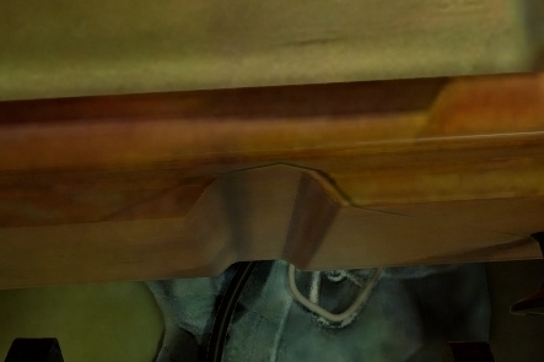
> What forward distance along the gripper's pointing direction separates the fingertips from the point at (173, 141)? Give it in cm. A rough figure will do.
About 2 cm
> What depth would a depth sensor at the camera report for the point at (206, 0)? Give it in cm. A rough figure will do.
About 27 cm
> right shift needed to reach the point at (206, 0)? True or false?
False
